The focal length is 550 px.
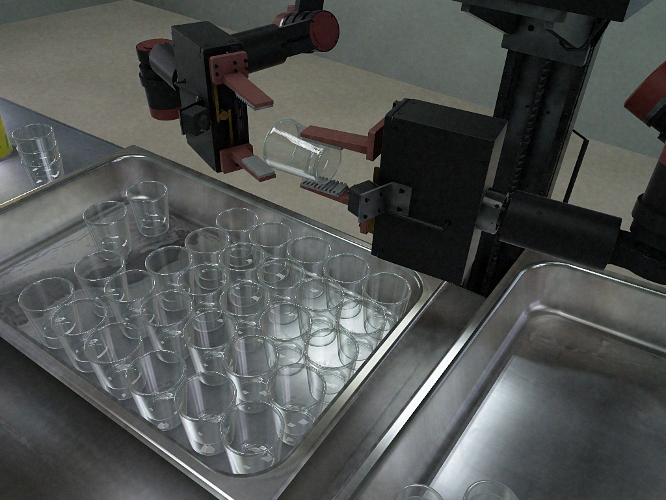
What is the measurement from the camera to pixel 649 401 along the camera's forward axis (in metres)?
0.54

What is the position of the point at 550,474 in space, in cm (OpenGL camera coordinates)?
(18.8, -19.3, -47.9)

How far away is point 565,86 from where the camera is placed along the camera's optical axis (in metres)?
0.98

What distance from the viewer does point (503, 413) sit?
20.99 inches

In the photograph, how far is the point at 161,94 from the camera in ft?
2.46

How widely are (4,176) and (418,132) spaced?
713 millimetres

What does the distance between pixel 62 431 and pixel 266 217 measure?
32.8cm

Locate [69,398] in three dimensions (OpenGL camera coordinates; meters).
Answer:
(-0.254, -0.143, -0.535)

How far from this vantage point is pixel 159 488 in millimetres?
467

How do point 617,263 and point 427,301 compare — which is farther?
point 427,301

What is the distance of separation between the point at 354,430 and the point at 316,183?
0.767ft

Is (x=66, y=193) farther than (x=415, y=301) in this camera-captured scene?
Yes

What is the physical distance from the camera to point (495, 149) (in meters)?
0.42

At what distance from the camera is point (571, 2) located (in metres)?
0.66

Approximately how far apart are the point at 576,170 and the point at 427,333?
0.64m

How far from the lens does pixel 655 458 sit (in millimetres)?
488
